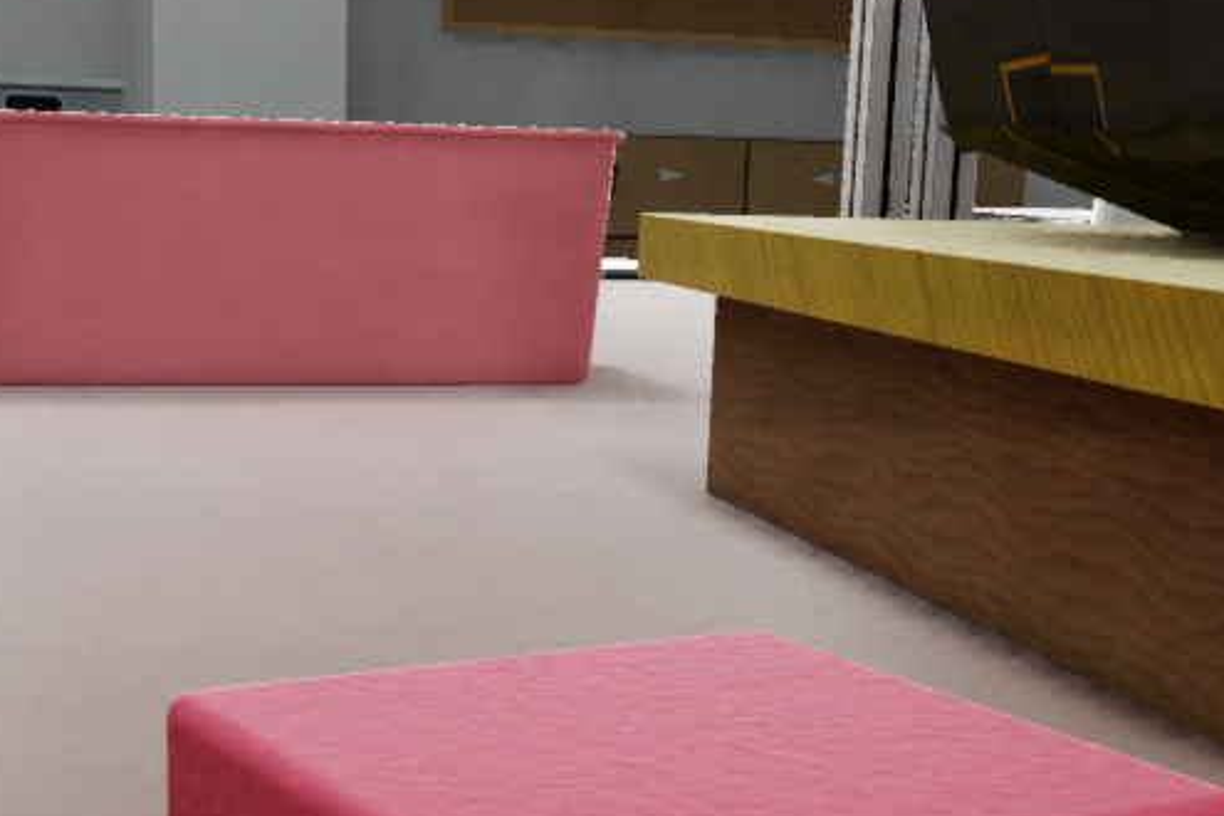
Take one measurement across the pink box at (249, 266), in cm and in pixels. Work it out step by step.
Real size ~ 11.1 cm
Opposite edges: (249, 119), (249, 385)
Apparent size = 385 - 119 = 266 px
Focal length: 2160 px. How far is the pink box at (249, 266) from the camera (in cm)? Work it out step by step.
Distance from the camera = focal length * real size / apparent size = 2160 * 11.1 / 266 = 90.1 cm
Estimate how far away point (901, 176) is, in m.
1.746
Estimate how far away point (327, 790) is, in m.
0.153
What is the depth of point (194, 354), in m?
0.915
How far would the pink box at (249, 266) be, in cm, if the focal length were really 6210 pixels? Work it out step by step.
Distance from the camera = focal length * real size / apparent size = 6210 * 11.1 / 266 = 259.1 cm
